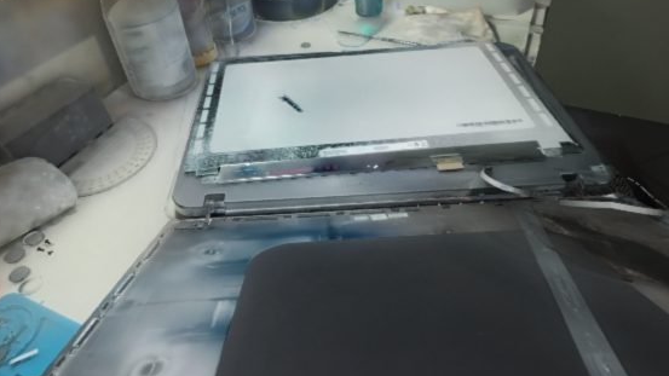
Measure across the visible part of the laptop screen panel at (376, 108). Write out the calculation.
Real span ≈ 35.6 cm
Edge pixels: (195, 123), (536, 95)
Span in the image = √((536 - 195)² + (123 - 95)²) = 342 px
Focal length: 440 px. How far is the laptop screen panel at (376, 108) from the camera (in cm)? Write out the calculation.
Depth = focal length × real span / span in the image = 440 × 35.6 / 342 = 45.8 cm
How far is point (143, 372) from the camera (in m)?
0.200
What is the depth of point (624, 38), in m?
1.652
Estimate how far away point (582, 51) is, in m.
1.745
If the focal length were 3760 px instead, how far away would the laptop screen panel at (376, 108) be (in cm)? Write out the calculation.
Depth = focal length × real span / span in the image = 3760 × 35.6 / 342 = 391.4 cm
